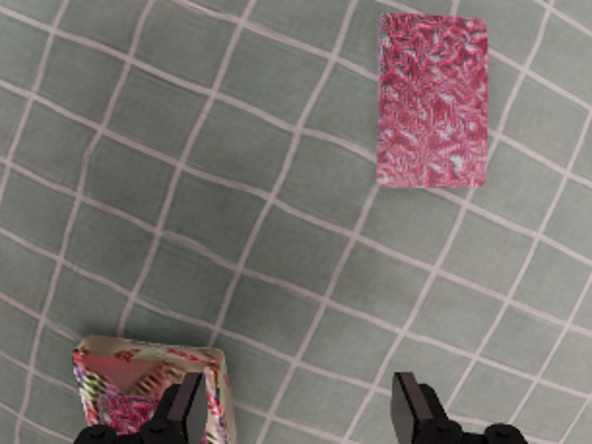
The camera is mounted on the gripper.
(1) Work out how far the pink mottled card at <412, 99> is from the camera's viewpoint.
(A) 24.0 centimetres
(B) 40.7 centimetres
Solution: (A)
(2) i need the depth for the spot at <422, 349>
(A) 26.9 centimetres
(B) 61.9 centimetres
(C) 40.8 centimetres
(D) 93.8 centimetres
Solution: (A)
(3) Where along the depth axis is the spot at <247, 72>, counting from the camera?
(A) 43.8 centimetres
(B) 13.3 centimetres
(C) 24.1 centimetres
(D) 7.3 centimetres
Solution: (C)
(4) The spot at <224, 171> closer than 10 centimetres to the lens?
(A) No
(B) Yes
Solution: (A)
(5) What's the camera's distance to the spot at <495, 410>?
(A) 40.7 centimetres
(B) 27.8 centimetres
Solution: (B)
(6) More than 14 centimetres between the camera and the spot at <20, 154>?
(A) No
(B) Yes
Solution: (B)
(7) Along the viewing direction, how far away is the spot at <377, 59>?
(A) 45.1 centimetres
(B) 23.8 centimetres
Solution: (B)
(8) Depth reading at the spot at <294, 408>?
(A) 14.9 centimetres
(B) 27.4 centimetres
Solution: (B)
